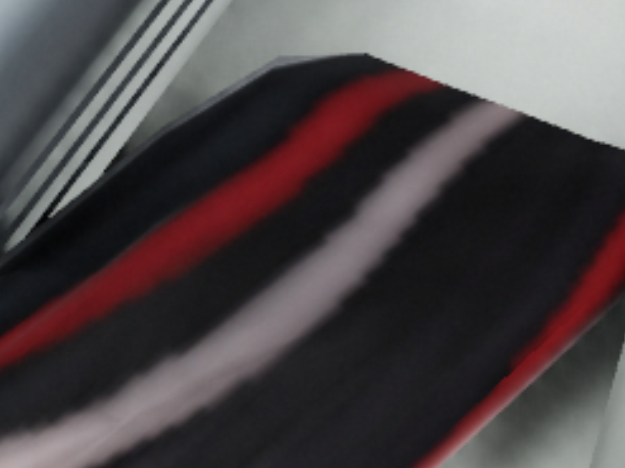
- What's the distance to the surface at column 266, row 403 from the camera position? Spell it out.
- two hundred fifteen millimetres
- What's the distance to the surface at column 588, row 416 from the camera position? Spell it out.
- two hundred fifty-six millimetres
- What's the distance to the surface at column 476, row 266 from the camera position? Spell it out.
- two hundred thirty-two millimetres
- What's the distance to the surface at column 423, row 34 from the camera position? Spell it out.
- two hundred seventy-nine millimetres
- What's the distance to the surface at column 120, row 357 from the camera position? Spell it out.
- two hundred thirteen millimetres
